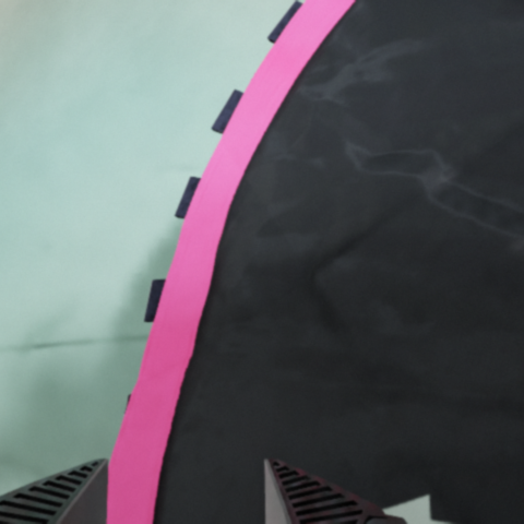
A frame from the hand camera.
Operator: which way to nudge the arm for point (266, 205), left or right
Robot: right
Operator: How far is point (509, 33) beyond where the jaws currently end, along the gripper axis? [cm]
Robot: 5.9cm
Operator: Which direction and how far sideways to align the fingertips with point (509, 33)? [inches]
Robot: 6.7in to the right
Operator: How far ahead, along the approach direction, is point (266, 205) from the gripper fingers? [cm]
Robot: 13.3cm
